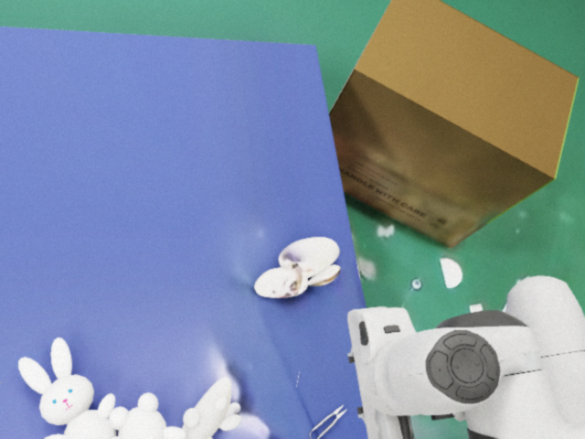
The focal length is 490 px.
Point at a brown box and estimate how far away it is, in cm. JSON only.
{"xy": [401, 118], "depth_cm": 158.5}
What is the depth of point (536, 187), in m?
1.585
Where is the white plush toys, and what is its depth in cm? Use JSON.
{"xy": [81, 422], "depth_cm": 84.7}
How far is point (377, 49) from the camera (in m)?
1.557
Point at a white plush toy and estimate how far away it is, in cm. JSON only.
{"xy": [213, 405], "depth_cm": 91.9}
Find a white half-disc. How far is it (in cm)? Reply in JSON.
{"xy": [453, 274], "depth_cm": 199.9}
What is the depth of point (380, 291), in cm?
190.3
